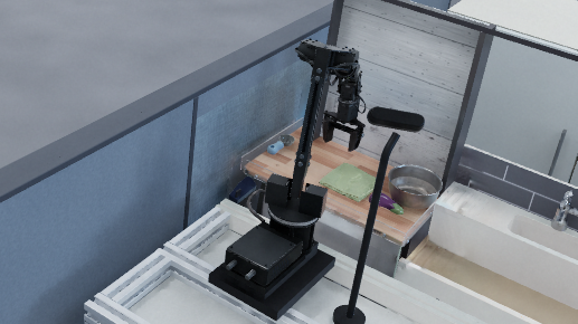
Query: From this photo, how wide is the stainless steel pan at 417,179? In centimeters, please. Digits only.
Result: 12
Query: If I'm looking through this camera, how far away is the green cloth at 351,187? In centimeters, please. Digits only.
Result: 178
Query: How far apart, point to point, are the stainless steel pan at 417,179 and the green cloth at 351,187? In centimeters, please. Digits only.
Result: 15
